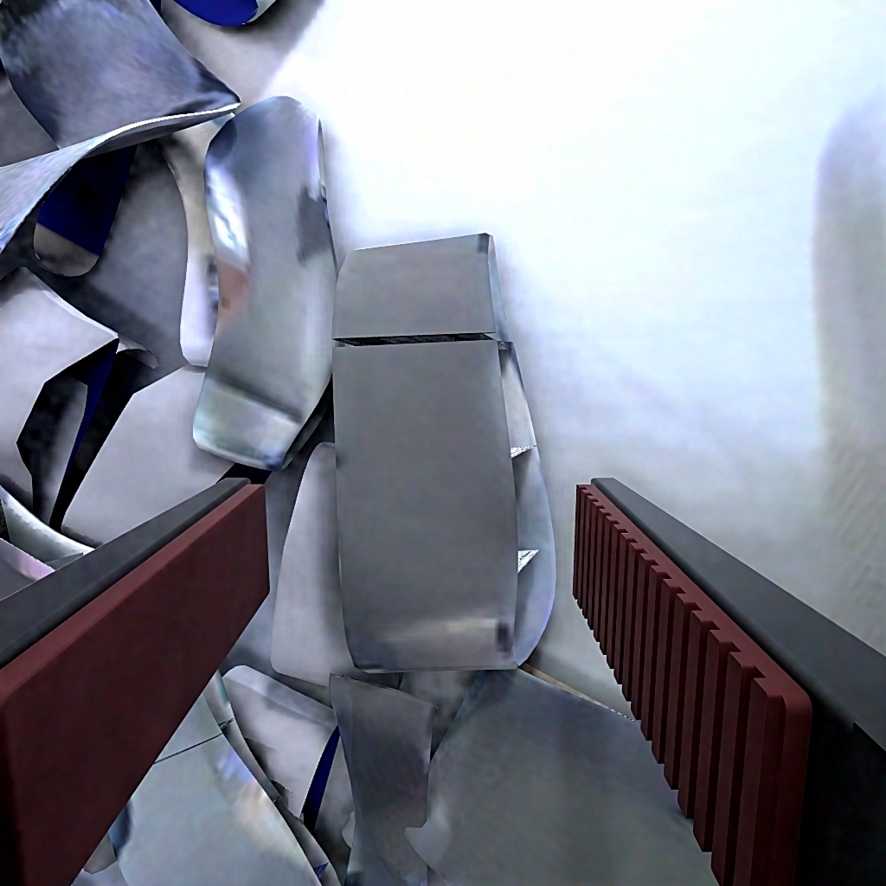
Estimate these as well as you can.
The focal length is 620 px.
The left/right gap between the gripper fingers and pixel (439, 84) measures 0.003m right.
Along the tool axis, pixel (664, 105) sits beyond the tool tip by 0.026m.
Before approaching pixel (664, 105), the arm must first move 0.050m right and 0.085m up.
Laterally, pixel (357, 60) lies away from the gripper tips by 0.015m left.
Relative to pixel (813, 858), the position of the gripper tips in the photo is higher.
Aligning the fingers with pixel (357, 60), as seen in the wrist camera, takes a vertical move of 0.100m up.
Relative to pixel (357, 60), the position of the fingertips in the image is lower.
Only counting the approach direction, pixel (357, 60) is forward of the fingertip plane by 0.042m.
